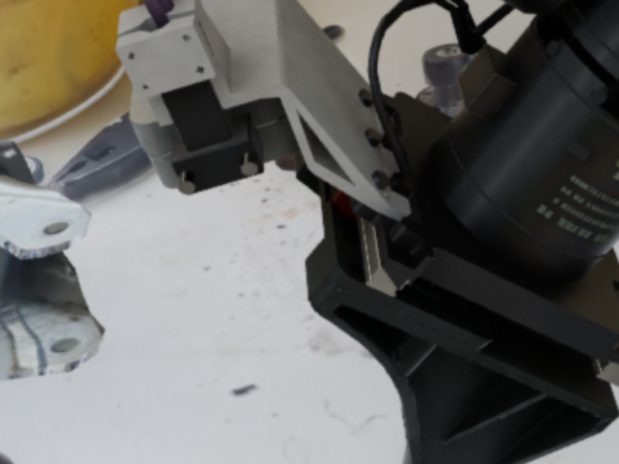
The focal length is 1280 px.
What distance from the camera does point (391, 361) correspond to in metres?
0.35

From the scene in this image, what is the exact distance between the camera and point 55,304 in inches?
18.75

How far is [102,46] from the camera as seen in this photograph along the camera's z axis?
2.119ft

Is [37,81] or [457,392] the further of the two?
[37,81]

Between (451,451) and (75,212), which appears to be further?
(75,212)

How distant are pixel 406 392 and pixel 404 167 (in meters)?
0.07

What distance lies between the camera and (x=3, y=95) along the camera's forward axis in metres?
0.61

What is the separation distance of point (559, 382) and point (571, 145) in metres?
0.07

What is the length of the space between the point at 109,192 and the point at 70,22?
0.09 meters

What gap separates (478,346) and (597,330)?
33mm

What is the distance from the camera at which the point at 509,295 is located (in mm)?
336

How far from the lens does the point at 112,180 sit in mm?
595

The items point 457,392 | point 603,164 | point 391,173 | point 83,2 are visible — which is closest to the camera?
point 603,164

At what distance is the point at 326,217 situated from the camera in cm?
34.6

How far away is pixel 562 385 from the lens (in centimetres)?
35.9

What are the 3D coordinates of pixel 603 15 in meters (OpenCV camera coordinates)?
(0.071, -0.053, 0.313)

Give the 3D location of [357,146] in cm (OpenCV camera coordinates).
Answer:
(1.3, -2.2, 33.5)

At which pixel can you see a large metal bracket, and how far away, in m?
(11, 289), 0.485 m
